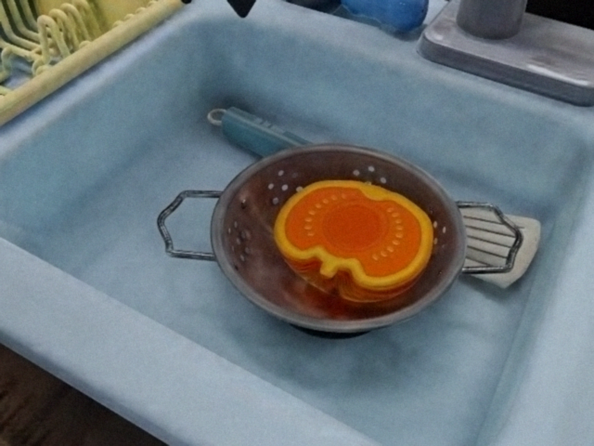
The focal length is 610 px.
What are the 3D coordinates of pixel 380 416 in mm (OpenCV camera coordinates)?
(31, 73, 228)

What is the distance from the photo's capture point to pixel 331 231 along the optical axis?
23.8 centimetres

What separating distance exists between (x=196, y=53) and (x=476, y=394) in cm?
21.7

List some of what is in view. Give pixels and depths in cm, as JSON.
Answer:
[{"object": "yellow dish rack", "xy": [109, 32], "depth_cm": 28.5}, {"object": "orange toy food slice", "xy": [341, 220], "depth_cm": 24.1}, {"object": "spatula", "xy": [274, 136], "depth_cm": 31.2}]

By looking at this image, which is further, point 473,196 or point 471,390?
point 473,196

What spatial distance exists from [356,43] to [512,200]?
0.111 metres

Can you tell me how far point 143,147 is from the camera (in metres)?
0.309

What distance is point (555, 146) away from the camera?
275 millimetres

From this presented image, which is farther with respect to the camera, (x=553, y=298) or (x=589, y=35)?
(x=589, y=35)

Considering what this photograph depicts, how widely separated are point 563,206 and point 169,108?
0.657 ft

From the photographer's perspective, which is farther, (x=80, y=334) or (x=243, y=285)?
(x=243, y=285)

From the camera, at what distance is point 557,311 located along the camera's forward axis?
7.53 inches

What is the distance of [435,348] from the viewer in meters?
0.249

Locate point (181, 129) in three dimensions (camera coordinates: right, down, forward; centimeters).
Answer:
(-6.2, -5.0, 32.8)

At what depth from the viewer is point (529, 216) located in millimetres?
301

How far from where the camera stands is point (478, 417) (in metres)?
0.225

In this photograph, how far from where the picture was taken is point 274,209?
0.273 metres

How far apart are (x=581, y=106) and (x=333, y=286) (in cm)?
13.7
